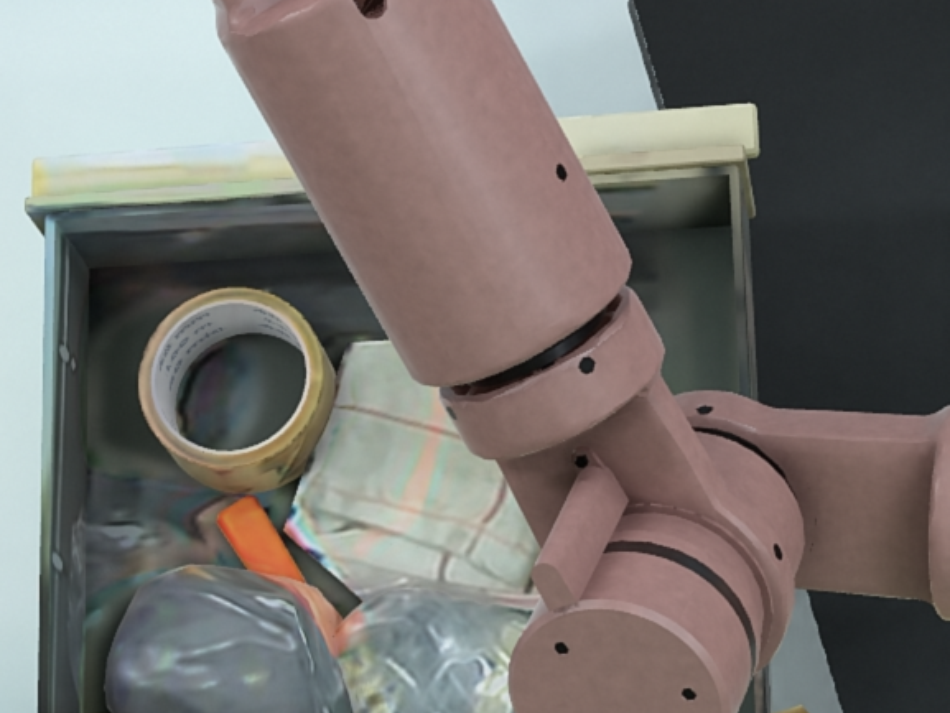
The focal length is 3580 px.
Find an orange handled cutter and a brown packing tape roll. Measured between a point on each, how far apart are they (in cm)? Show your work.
Orange handled cutter: at (252, 535), depth ≈ 175.4 cm
Brown packing tape roll: at (176, 335), depth ≈ 176.1 cm
Difference across the image ≈ 10.5 cm
Depth difference = 176.1 - 175.4 = 0.7 cm
Total distance = √(difference across the image² + depth difference²) = √(10.5² + 0.7²) = 10.5 cm
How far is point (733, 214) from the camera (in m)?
1.698
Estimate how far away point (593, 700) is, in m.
1.023
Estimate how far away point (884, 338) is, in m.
1.913
